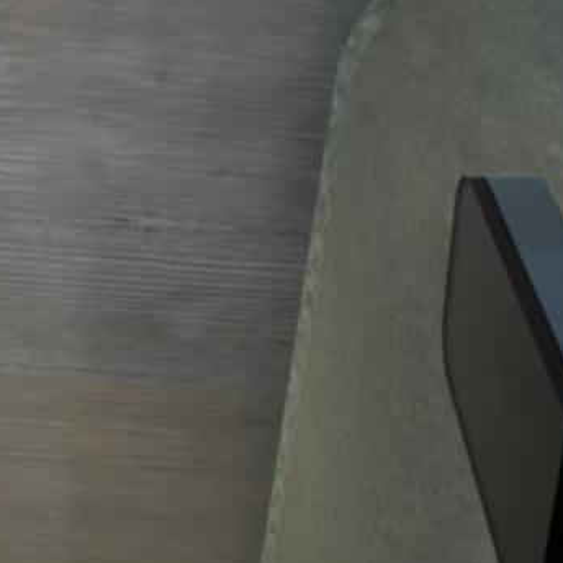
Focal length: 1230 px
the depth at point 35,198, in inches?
23.5 in

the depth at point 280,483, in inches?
21.7 in

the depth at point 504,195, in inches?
4.2 in

